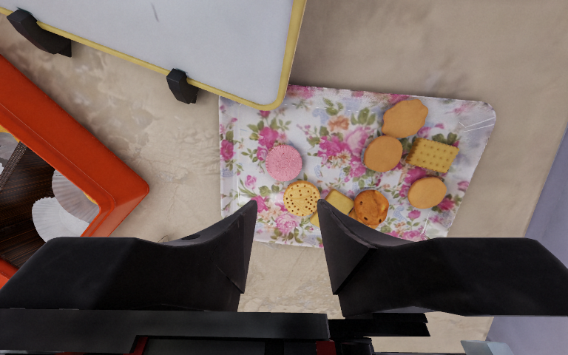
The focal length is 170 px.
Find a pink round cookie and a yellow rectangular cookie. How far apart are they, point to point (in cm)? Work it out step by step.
Pink round cookie: pixel (285, 157), depth ~ 20.5 cm
Yellow rectangular cookie: pixel (427, 154), depth ~ 19.7 cm
Difference in the image plane ~ 16.6 cm
Depth difference = 20.5 - 19.7 = 0.8 cm
Distance = sqrt(difference in the image plane**2 + depth difference**2) = sqrt(16.6**2 + 0.8**2) = 16.6 cm
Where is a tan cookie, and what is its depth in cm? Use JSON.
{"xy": [399, 126], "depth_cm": 18.8}
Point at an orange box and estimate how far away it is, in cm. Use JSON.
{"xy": [100, 163], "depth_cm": 20.5}
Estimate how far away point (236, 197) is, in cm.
23.2
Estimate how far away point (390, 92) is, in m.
0.191
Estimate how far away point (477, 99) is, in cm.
18.9
